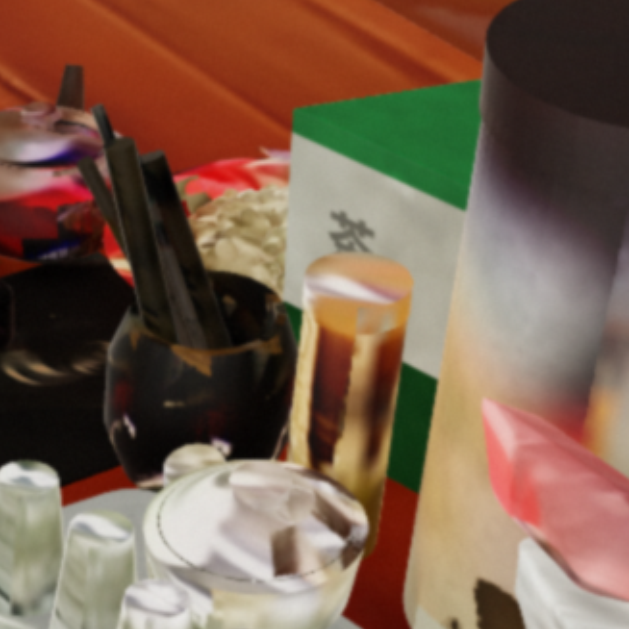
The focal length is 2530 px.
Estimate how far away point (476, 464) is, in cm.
109.6
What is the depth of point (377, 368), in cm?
115.7
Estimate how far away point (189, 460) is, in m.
1.147
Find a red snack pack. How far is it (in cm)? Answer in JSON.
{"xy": [626, 562], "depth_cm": 100.3}
